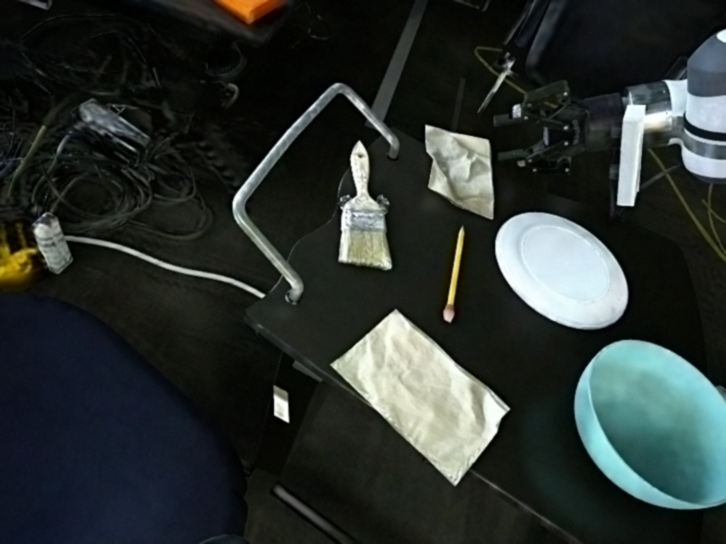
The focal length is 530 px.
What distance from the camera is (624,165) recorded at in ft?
2.26

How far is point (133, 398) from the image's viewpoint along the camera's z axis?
71.8cm

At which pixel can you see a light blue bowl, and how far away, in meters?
(662, 448), 0.576 meters

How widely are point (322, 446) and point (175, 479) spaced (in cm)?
56.3

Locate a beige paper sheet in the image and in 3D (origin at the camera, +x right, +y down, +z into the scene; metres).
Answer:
(418,380), at (0.058, 0.113, 0.554)

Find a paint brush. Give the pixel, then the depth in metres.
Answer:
(363, 237), 0.638 metres

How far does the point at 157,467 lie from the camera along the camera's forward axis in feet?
2.18

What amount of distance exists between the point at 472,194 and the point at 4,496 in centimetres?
68.0

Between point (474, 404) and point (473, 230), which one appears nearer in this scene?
point (474, 404)

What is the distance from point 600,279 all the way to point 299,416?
1.565ft

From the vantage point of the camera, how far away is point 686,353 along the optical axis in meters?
0.68

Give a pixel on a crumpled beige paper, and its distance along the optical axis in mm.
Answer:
[451, 177], 755 mm

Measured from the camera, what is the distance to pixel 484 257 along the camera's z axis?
0.69 m

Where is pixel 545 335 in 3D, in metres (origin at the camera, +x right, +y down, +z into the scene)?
(0.218, 0.076, 0.635)

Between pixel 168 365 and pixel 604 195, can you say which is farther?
pixel 604 195

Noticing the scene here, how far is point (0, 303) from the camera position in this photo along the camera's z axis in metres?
0.73

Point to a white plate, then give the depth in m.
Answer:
(587, 282), 0.691 m

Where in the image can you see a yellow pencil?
[448,310]

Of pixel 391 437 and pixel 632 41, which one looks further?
pixel 632 41

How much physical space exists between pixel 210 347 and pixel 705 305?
1.62m

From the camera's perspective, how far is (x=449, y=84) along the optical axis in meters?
2.22

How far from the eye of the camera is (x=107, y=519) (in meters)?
0.61

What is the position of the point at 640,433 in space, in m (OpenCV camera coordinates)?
(0.302, 0.177, 0.580)
